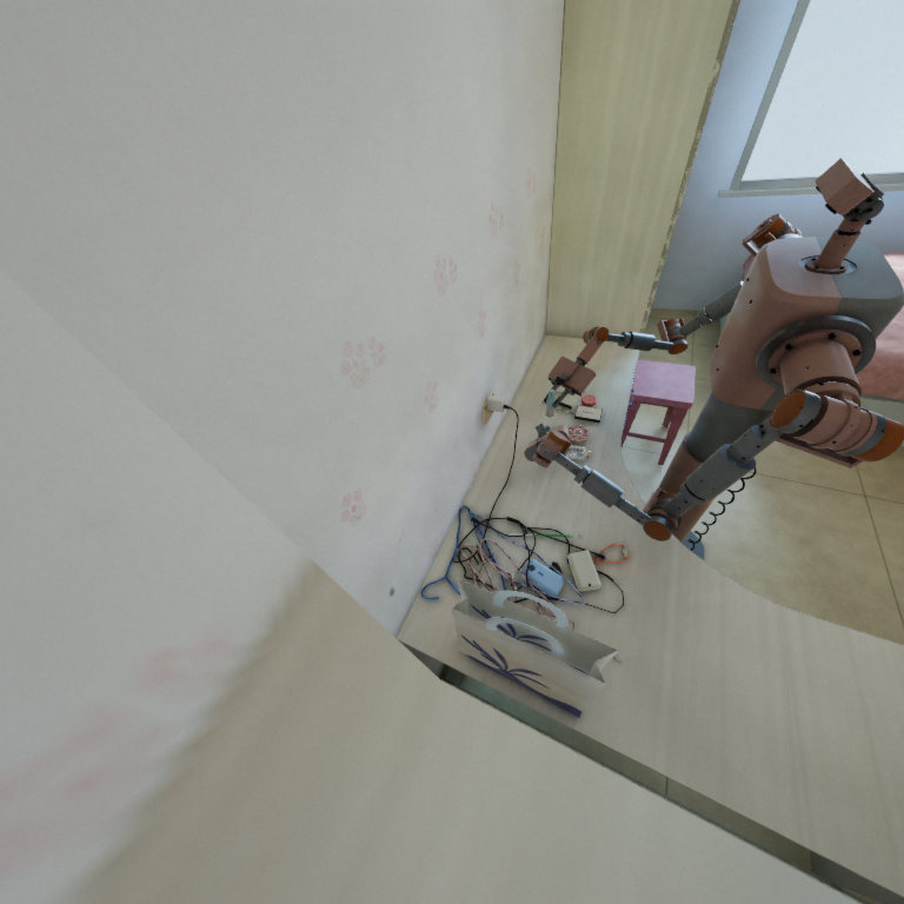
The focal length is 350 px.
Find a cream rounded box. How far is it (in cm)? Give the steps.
Position in the image: (582, 577)
Edges: (577, 551), (590, 589)
Size in pixels = sqrt((590 - 577)^2 + (589 - 551)^2) = 40 px
Real size: about 10.7 cm
Distance from the camera = focal length * real size / size in pixels = 350 * 10.7 / 40 = 93.6 cm
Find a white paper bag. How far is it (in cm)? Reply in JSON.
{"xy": [517, 647], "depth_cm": 65.4}
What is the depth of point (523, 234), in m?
1.164
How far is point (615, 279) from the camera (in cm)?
150.5
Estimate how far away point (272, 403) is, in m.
0.446
